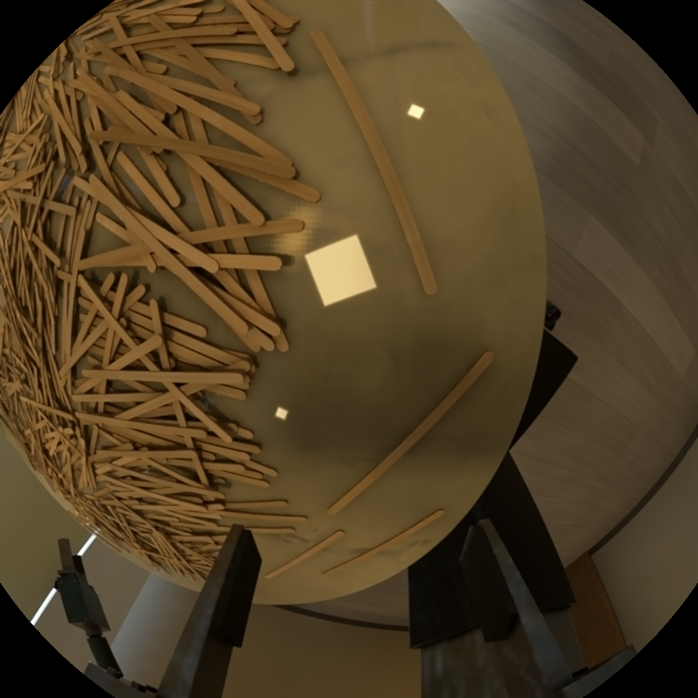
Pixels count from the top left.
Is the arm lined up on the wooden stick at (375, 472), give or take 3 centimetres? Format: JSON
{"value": true}
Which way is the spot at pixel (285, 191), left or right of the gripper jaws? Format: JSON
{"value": "left"}
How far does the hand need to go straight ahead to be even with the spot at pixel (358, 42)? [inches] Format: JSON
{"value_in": 1.9}
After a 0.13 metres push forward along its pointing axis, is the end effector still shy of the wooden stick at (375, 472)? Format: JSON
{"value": false}
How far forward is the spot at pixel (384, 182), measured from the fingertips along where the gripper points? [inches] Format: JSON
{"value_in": 2.0}
